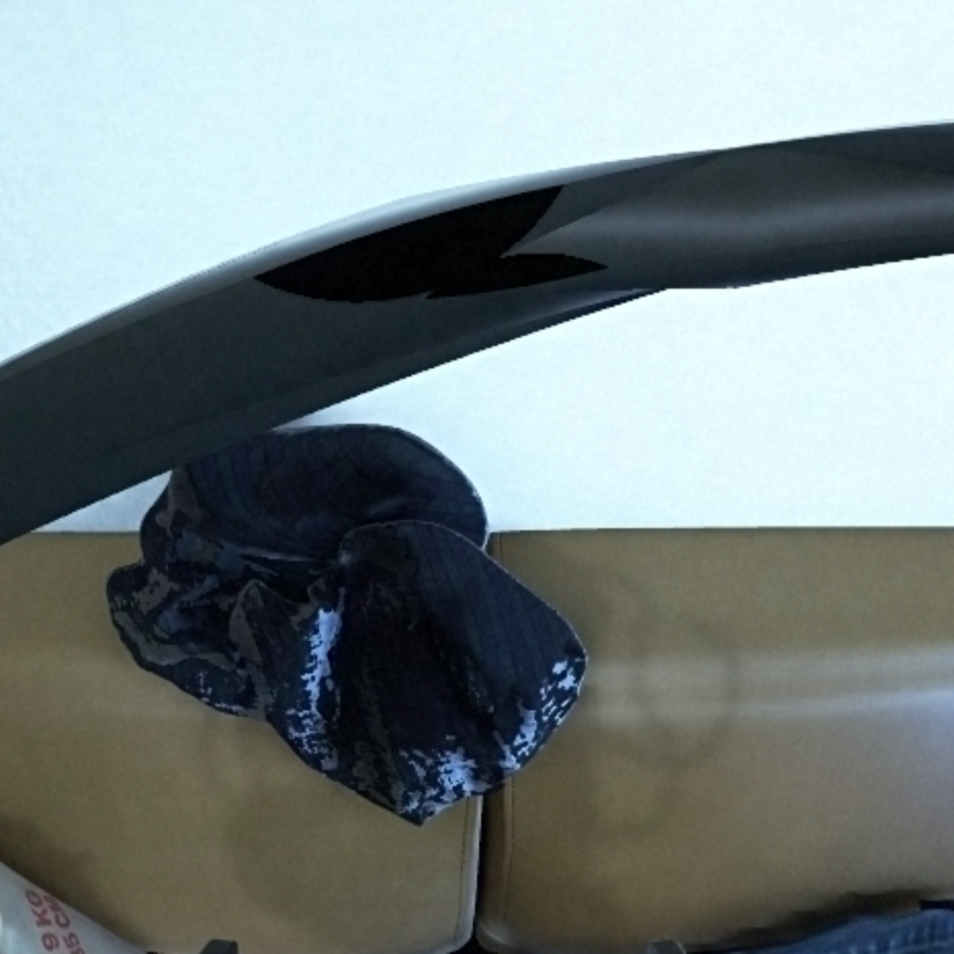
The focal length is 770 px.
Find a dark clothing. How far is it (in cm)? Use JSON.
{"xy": [426, 682], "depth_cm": 37.1}
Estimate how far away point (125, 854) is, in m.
0.471
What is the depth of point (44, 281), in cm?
34.7
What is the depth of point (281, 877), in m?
0.484
